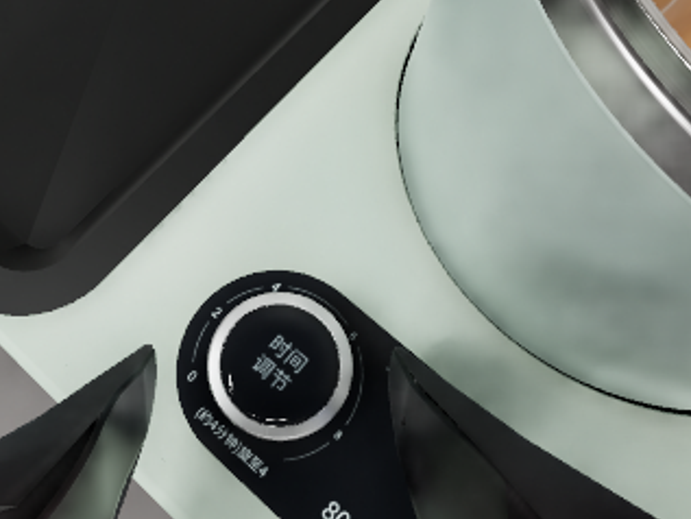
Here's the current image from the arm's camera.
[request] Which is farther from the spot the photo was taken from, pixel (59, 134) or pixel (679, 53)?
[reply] Pixel (59, 134).
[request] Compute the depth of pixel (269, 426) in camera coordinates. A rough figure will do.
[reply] Around 12cm.
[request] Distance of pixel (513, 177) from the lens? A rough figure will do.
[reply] Around 11cm.
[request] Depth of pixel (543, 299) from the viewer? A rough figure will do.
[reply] Around 13cm.
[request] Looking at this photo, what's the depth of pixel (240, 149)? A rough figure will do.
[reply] Around 16cm.
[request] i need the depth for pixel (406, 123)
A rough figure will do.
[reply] Around 16cm.
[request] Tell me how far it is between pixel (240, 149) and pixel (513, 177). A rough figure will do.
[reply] Around 8cm.
